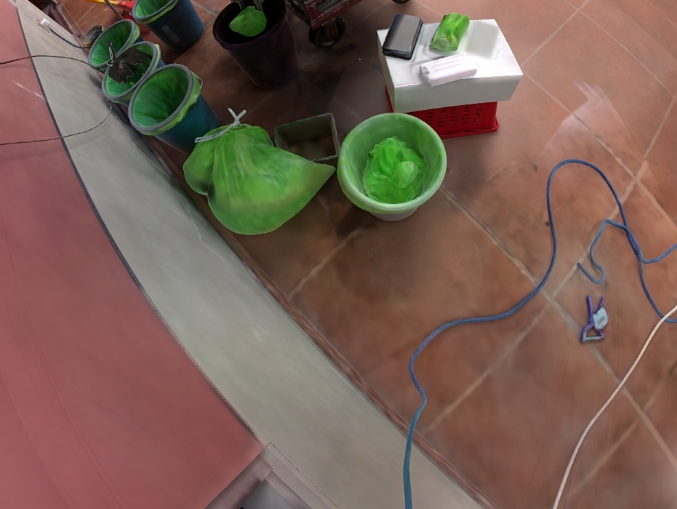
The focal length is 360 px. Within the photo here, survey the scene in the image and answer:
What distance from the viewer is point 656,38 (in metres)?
1.032

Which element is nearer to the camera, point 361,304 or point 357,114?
point 361,304

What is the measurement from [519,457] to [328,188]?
3.621ft

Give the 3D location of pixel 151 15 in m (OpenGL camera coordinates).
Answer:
(-0.746, 0.959, -1.064)

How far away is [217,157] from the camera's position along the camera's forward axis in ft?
3.060

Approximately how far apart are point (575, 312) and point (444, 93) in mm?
796

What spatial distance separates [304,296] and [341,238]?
21.4 cm

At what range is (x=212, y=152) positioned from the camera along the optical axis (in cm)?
96.1

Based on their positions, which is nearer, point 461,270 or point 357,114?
point 461,270

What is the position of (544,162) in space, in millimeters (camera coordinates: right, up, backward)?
(710, 315, -1054)

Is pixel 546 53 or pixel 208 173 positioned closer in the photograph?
pixel 208 173

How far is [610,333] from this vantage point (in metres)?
0.939

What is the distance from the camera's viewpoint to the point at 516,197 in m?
1.054

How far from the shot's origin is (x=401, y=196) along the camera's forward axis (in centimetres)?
92.1

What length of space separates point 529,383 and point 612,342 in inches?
13.48

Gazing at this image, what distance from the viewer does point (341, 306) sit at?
109.0cm

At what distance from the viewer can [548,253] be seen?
1.014 metres

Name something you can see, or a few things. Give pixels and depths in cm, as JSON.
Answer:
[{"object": "crumpled green bag", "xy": [393, 164], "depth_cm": 91.2}, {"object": "tied bag", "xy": [269, 199], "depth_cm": 90.3}, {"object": "dark phone", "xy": [405, 38], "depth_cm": 80.5}, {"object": "white cable", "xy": [557, 501], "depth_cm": 80.0}]
